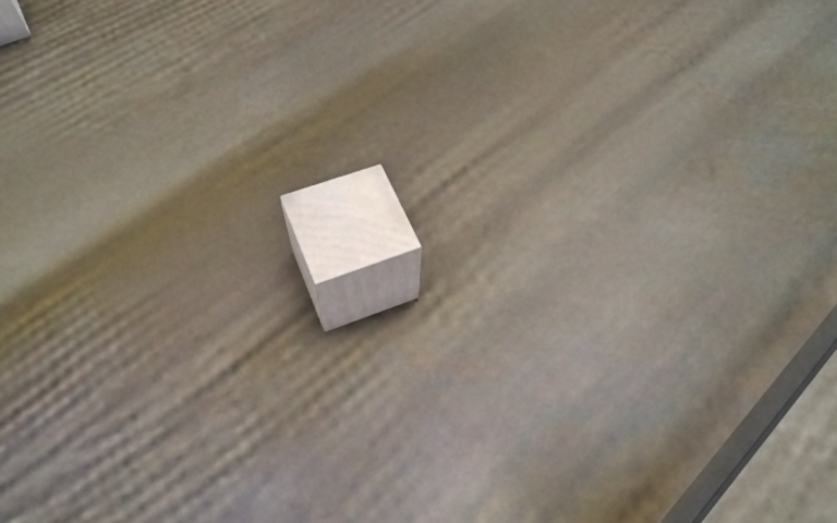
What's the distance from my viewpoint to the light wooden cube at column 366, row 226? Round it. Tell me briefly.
7 inches or so.
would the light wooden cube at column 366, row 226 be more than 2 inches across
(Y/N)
N
